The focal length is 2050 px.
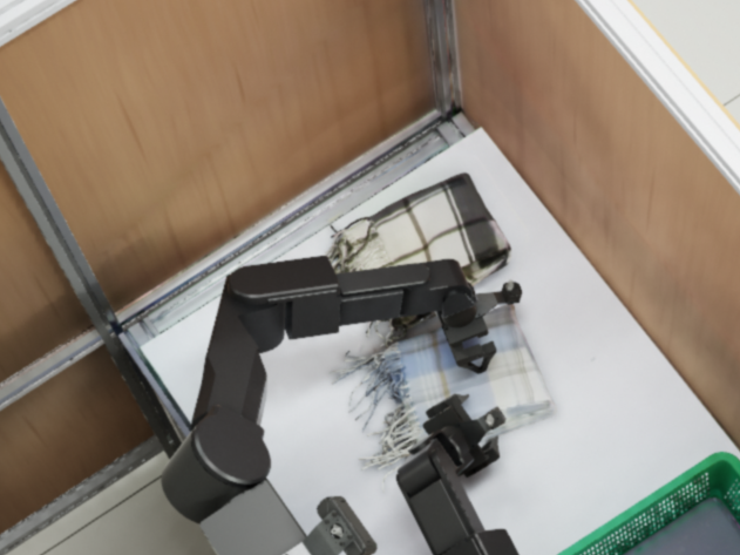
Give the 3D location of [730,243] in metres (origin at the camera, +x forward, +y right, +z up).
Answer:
(2.762, 0.485, 0.046)

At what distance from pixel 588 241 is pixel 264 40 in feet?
2.165

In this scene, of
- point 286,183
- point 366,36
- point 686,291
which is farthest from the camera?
point 286,183

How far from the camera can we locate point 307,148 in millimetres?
3472

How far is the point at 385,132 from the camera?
359.6cm

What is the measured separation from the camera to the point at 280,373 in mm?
3409

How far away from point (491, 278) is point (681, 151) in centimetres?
77.3

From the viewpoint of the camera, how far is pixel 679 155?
2736 mm

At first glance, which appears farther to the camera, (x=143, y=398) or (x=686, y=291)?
(x=143, y=398)

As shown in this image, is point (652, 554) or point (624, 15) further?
point (652, 554)

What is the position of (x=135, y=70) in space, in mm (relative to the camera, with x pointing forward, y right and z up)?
(2956, -338, 297)

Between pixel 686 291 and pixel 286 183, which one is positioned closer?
pixel 686 291

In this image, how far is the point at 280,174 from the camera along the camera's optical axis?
3490 mm

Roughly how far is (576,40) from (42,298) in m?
1.029

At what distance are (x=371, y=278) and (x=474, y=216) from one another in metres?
0.325

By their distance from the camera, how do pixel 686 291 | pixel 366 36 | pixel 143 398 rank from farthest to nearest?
pixel 143 398 > pixel 366 36 > pixel 686 291

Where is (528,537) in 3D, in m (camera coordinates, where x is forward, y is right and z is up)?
(3.267, 0.252, -0.414)

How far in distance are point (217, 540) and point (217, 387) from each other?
0.266 m

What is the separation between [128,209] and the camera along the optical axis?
3274mm

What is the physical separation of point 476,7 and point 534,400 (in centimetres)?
64.1

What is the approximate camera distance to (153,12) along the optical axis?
2861 mm

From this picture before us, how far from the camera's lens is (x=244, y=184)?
11.294ft

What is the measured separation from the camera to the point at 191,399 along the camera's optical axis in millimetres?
3404
